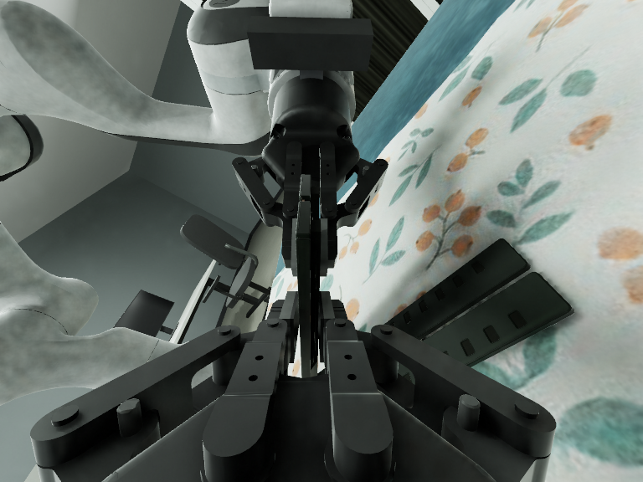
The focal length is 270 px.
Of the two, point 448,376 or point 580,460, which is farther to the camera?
point 580,460

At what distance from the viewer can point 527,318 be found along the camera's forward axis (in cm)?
14.8

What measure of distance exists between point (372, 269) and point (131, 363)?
1.612ft

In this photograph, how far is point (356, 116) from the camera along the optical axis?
1.374 meters

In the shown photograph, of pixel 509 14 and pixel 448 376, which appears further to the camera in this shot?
pixel 509 14

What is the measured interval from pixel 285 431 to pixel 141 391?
1.70 inches

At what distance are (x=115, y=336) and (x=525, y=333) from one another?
0.629 m

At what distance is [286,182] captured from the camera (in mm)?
201

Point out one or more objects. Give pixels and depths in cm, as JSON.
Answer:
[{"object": "black folding stand", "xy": [516, 313], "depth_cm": 15.5}]

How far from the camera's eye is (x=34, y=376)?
41.8cm

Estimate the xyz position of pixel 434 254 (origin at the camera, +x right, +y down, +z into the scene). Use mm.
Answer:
(101, 12, 238)

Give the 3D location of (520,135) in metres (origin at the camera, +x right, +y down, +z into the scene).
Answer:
(0.165, -0.087, 0.222)

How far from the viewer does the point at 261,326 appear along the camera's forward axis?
0.110 metres

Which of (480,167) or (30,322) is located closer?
(480,167)

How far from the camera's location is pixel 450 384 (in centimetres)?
7.9

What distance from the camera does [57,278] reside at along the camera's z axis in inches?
19.78

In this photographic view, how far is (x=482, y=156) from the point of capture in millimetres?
248

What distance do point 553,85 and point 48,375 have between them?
2.452 feet
